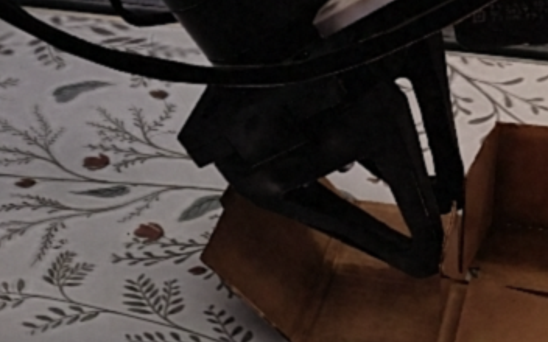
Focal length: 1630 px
Give me the range from the camera to pixel (195, 204).
Answer:
Close to 67.4 centimetres.
Which is closer to the camera if you compare pixel (3, 122) and pixel (198, 73)?
Answer:
Pixel (198, 73).
How far is pixel (207, 31) from where the picture was taken?
Answer:
Pixel (207, 31) sits about 54.9 centimetres away.
Distance of pixel (165, 170) from the lens?
Answer:
It's roughly 69.4 centimetres from the lens.
